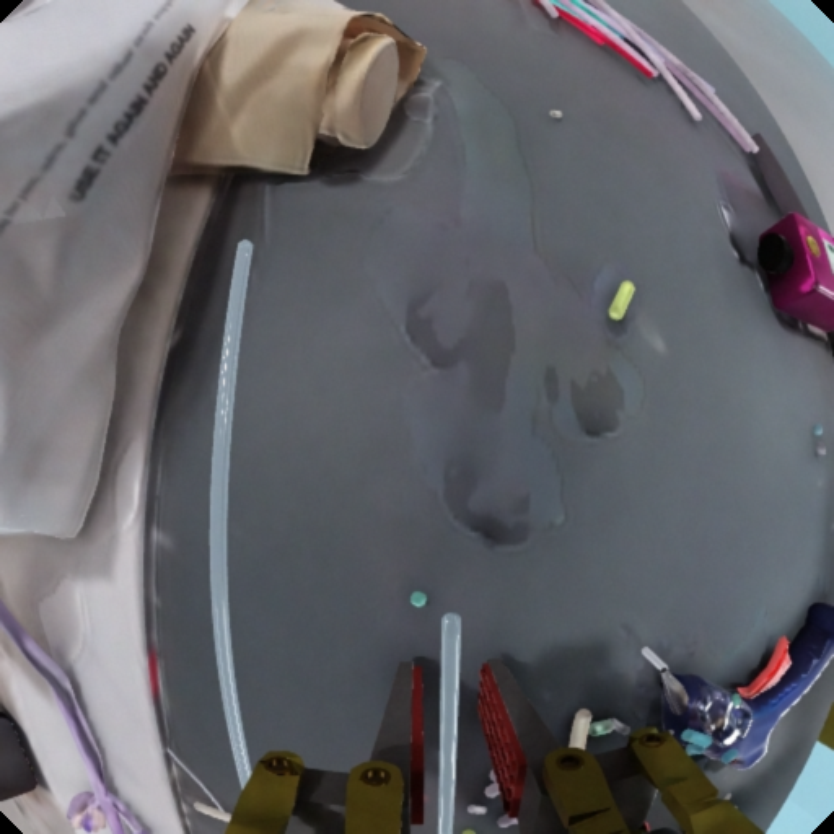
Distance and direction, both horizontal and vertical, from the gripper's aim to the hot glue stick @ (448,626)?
left: 0.0 cm / up: 2.3 cm
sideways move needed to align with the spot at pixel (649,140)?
right: 12.4 cm
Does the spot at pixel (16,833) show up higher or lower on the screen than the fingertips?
lower
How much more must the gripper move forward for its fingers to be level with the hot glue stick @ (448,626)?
approx. 0.9 cm
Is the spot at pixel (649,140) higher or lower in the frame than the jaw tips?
higher
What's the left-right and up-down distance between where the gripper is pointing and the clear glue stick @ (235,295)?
left: 8.4 cm / up: 14.6 cm
